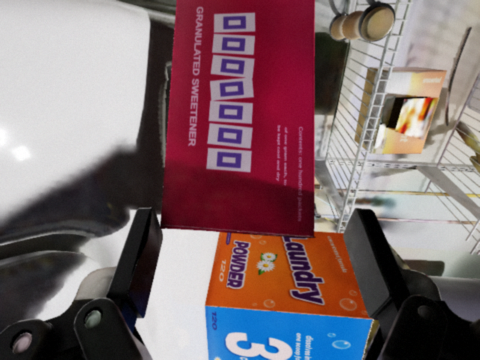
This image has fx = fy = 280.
fingertip-nearest of point (x=120, y=13), point (x=241, y=103):
point (x=241, y=103)
depth reading for point (x=279, y=258):
414 mm
point (x=279, y=258) left or right of hand:
right
